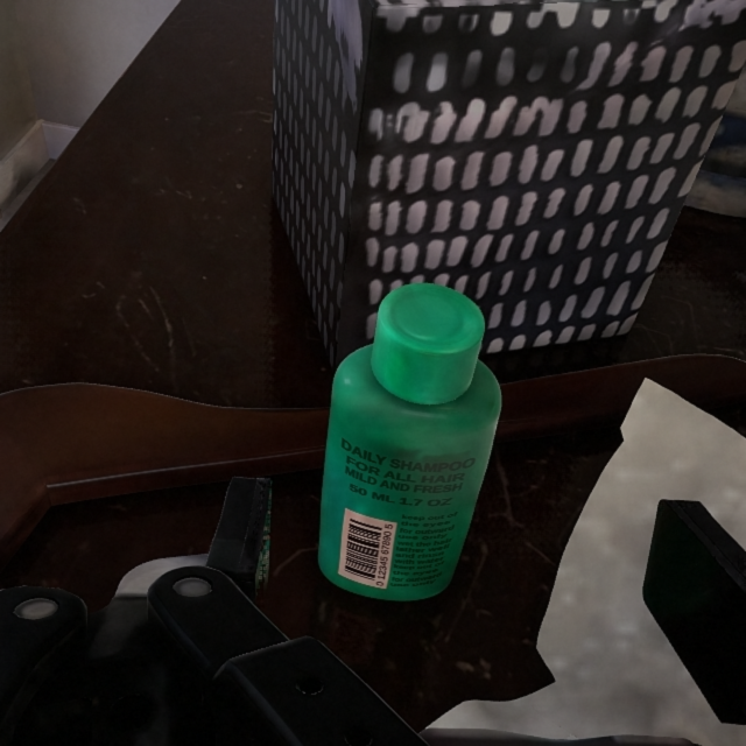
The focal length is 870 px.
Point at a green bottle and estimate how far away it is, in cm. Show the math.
Location: (399, 456)
Edges: (324, 464), (481, 486)
Size in the image = sqrt((481 - 324)^2 + (486 - 464)^2) = 159 px
Physical size: about 3.8 cm
Distance = focal length * physical size / size in the image = 870 * 3.8 / 159 = 20.8 cm
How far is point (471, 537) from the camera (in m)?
0.261
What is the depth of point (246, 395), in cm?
29.2
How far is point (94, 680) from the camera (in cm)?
10.6
